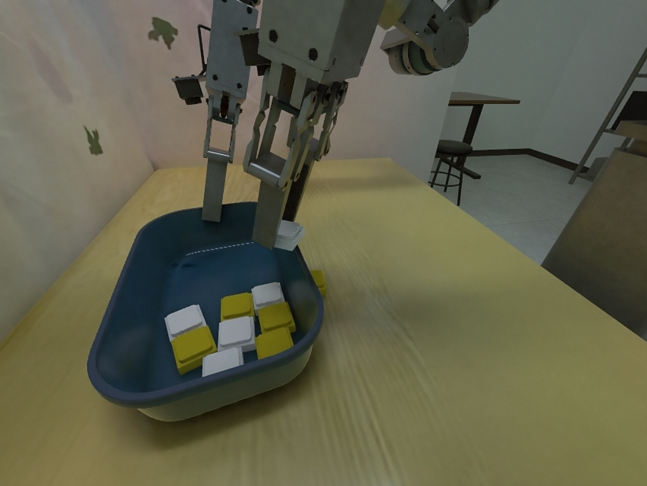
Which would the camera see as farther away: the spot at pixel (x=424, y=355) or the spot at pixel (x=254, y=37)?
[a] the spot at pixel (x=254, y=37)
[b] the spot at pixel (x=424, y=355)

[b]

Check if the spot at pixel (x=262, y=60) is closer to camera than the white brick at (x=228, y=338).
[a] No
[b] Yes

[b]

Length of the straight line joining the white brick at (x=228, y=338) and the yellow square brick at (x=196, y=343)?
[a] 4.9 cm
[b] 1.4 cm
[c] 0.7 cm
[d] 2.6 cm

[d]

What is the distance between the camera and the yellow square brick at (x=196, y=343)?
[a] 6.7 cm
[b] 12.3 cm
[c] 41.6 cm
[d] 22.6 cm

[d]

